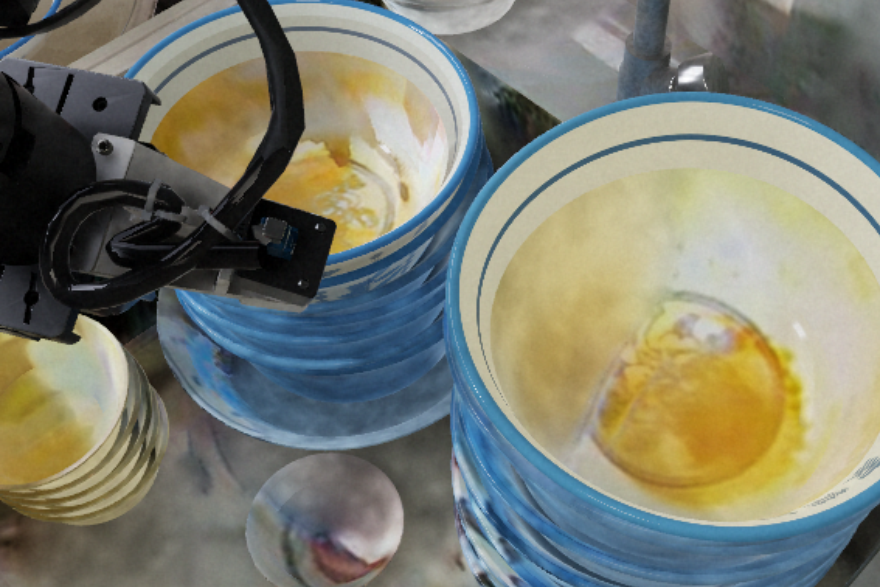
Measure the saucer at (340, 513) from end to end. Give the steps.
Actual size ≈ 9.9 cm
Edge pixels: (268, 582), (380, 470)
Size in the image = √((380 − 268)² + (582 − 470)²) = 158 px
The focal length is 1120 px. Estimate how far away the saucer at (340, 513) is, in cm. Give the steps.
Depth = focal length × actual size ÷ size in the image = 1120 × 9.9 ÷ 158 = 70.2 cm
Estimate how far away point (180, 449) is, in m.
0.76
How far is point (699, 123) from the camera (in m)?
0.49
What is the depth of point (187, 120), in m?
0.66
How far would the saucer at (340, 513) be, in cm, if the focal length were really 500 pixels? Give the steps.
Depth = focal length × actual size ÷ size in the image = 500 × 9.9 ÷ 158 = 31.3 cm
